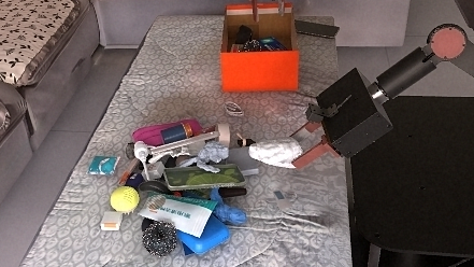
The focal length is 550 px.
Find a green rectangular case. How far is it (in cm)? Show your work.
Location: (231, 173)
Opposite edges: (165, 179), (242, 174)
Apparent span = √((242 − 165)² + (179 − 174)²) = 77 px
True span ≈ 15.2 cm
Depth = focal length × true span / apparent span = 550 × 15.2 / 77 = 108.6 cm
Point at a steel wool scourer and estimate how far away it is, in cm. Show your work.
Location: (163, 234)
Opposite edges: (141, 239), (176, 239)
Apparent span = 176 − 141 = 35 px
True span ≈ 5.8 cm
Depth = focal length × true span / apparent span = 550 × 5.8 / 35 = 91.1 cm
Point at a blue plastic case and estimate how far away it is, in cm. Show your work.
Location: (214, 232)
Opposite edges: (185, 244), (224, 224)
Apparent span = √((224 − 185)² + (244 − 224)²) = 44 px
True span ≈ 7.7 cm
Depth = focal length × true span / apparent span = 550 × 7.7 / 44 = 96.2 cm
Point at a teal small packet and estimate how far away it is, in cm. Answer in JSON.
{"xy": [105, 163], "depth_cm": 114.1}
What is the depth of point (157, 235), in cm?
94.4
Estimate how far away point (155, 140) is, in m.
1.205
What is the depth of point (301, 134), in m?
0.981
